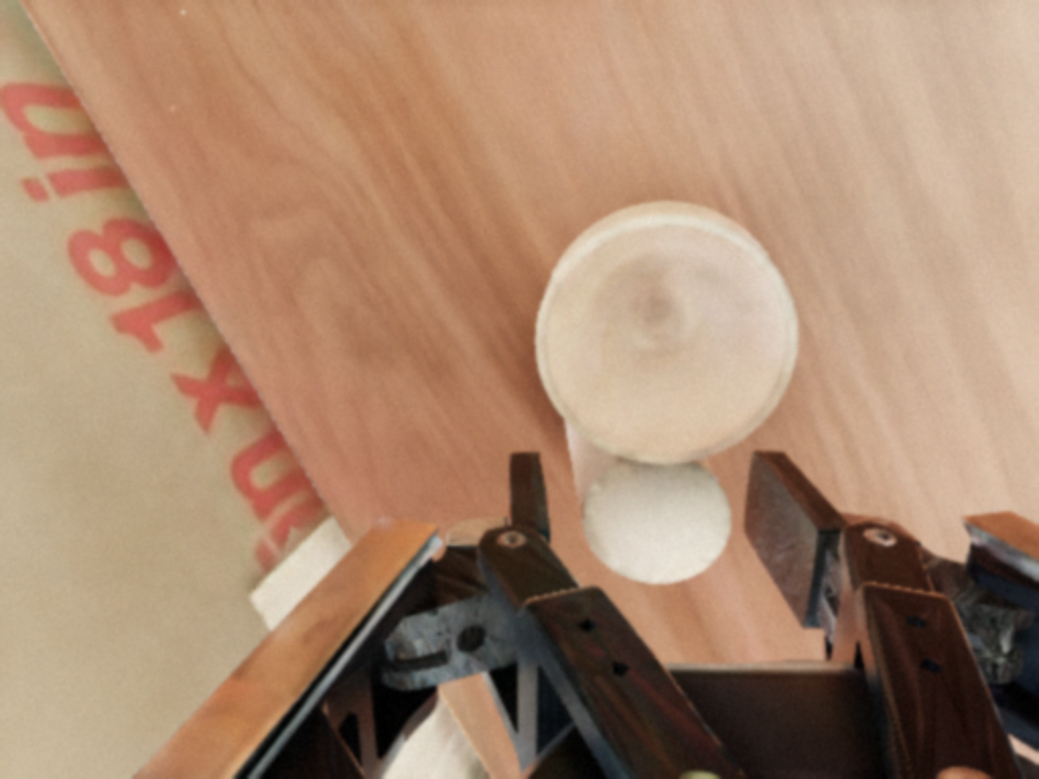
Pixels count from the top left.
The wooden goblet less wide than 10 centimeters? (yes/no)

Yes

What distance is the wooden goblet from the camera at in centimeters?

15.6 centimeters

